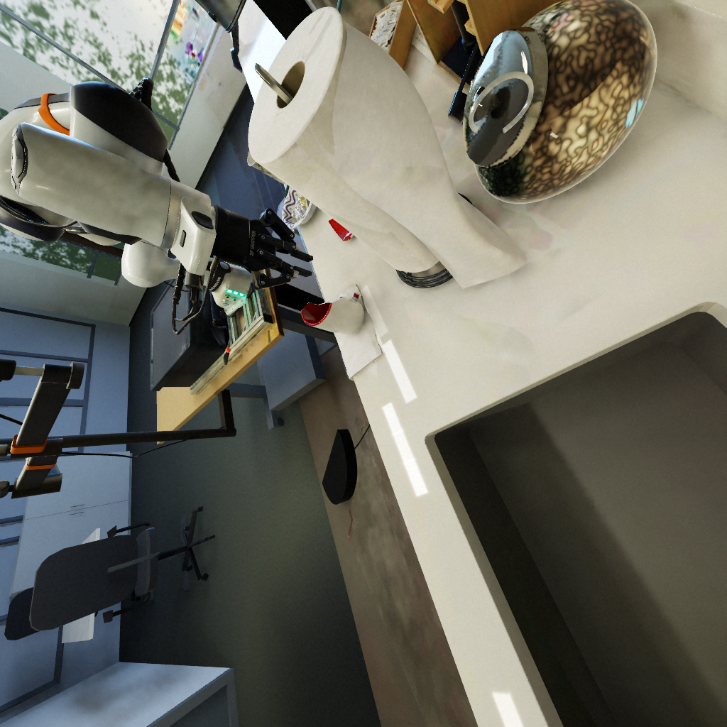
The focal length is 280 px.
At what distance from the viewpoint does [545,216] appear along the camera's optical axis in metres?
0.41

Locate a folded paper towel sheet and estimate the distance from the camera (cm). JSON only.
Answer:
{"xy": [363, 350], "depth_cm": 59.3}

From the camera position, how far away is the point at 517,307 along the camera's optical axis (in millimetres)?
417

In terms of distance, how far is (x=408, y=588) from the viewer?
135.6 cm

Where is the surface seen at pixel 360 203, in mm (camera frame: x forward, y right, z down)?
(326, -4, -188)

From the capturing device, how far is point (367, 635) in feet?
4.80

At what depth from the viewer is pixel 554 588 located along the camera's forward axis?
1.717ft

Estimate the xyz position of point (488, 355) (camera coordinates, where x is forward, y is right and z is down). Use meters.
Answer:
(0.435, 0.195, -0.013)

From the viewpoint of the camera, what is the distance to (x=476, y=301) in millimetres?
457

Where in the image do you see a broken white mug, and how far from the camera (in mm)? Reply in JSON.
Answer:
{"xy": [331, 315], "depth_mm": 527}

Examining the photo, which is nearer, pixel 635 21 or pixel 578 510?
pixel 635 21

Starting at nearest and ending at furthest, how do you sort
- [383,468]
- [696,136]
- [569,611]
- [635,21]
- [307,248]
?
[635,21], [696,136], [569,611], [307,248], [383,468]

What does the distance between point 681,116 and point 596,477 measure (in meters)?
0.53

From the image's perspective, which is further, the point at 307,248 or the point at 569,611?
the point at 307,248

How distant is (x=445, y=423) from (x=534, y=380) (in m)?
0.15

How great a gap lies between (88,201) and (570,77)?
1.707ft

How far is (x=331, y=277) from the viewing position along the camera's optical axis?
0.70 metres

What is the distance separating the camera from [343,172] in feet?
0.94

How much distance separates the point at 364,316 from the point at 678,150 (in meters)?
0.49

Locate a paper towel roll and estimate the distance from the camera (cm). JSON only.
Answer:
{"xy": [359, 108], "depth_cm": 24.9}
